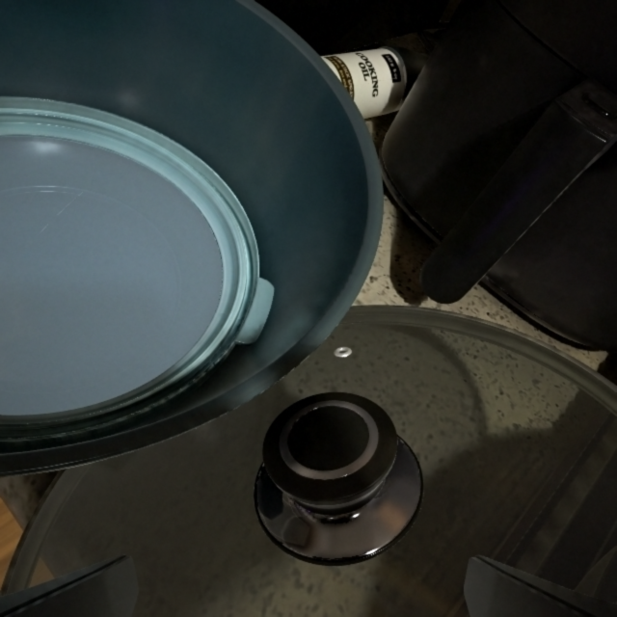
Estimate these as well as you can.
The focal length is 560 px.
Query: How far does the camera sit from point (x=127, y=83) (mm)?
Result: 344
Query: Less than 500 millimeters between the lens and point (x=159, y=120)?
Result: yes
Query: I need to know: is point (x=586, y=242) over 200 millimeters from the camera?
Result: yes
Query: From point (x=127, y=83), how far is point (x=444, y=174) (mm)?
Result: 215
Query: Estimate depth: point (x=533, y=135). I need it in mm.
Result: 283
